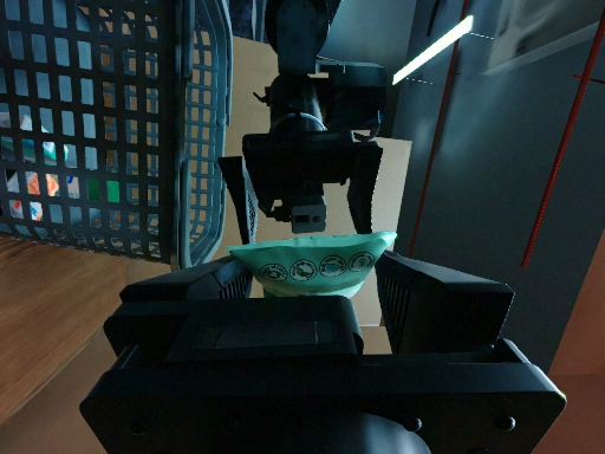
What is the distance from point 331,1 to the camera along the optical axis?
0.211 m

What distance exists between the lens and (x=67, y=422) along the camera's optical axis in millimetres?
399

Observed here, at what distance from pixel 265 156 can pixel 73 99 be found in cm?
23.4

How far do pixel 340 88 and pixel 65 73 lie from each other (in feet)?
0.981

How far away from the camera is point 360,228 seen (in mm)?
210

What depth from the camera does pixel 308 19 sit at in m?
0.213

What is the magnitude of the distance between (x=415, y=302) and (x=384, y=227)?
0.762 metres

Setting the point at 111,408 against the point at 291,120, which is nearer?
the point at 111,408

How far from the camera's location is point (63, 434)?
38.2cm

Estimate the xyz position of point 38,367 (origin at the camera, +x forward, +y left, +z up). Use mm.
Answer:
(442, 469, -249)

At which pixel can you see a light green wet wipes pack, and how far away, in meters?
(330, 254), 0.126 meters

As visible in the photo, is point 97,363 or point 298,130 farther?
point 97,363

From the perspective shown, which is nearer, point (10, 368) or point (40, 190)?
point (40, 190)

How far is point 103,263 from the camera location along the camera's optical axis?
23.70 inches

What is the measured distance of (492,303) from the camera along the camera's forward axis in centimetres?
7.7

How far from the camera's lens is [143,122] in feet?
0.942

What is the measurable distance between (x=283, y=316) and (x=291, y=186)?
0.645 feet

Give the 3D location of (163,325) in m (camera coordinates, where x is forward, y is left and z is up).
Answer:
(0.070, 0.039, -0.028)

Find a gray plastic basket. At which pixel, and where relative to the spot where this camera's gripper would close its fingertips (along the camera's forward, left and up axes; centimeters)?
(40,40), offset (21.0, 39.1, 29.3)
